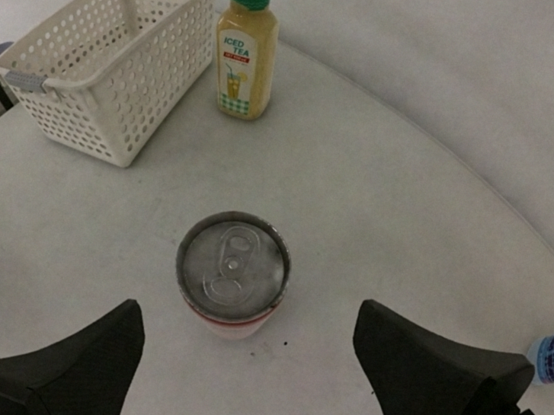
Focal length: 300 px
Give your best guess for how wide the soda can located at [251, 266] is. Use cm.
Best guess: 5.7 cm.

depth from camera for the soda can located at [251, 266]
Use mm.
140 mm, roughly.

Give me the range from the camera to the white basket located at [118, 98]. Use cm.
I'd estimate 25.7 cm.

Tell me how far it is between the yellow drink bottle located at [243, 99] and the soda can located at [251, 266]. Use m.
Around 0.258 m, point to point.

